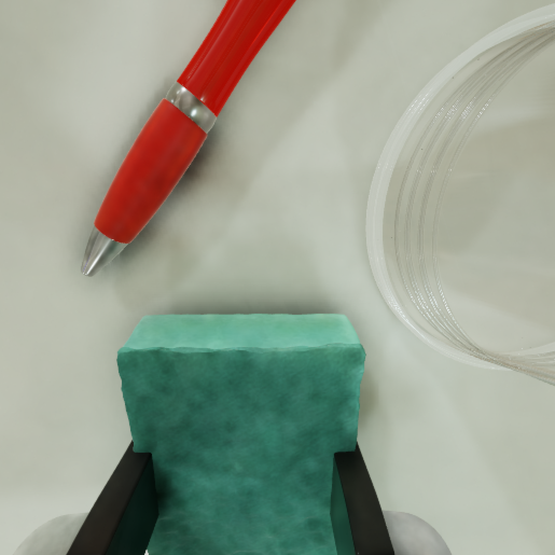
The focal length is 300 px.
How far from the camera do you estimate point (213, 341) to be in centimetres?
7.4

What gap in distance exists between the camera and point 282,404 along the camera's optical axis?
0.07 metres

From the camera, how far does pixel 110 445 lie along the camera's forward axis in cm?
10.7

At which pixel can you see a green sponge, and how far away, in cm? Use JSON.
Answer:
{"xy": [223, 497], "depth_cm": 8.0}

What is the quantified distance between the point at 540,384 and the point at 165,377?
0.411 ft

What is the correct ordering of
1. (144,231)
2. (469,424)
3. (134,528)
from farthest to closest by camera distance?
(469,424), (144,231), (134,528)

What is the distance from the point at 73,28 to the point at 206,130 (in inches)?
1.65

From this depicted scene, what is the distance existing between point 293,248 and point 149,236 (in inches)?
1.71

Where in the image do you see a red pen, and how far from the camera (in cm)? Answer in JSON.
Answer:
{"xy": [238, 43], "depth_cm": 6.7}

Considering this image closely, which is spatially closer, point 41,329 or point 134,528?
point 134,528

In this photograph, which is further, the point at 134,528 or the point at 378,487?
the point at 378,487

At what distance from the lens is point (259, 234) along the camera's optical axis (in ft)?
0.29

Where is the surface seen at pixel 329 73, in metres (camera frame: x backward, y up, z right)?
(-0.079, 0.053, 0.013)

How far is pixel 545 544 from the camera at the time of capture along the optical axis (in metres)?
0.13

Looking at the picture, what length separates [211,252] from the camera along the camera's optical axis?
0.09 m

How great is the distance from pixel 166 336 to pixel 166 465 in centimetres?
3.5

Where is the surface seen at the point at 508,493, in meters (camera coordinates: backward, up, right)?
(-0.119, -0.086, 0.091)

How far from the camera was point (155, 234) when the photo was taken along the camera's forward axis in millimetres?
88

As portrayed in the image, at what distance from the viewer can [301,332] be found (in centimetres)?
7.7
